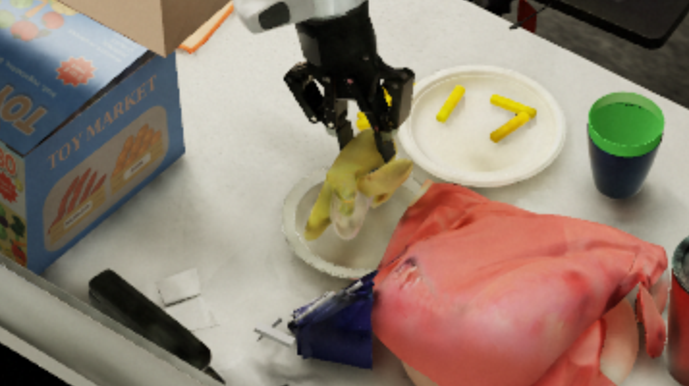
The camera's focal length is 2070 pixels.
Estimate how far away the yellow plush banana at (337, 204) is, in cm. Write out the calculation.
Actual span ≈ 11.2 cm
Edge pixels: (306, 240), (381, 155)
Apparent span = √((381 - 306)² + (240 - 155)²) = 113 px
Depth = focal length · actual span / apparent span = 2070 · 11.2 / 113 = 205.2 cm
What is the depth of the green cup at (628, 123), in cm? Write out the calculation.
Actual span ≈ 7.9 cm
Edge pixels: (588, 123), (665, 123)
Apparent span = 665 - 588 = 77 px
Depth = focal length · actual span / apparent span = 2070 · 7.9 / 77 = 212.4 cm
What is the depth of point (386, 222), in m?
2.099
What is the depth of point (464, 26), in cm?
231.4
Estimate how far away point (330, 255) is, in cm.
206.2
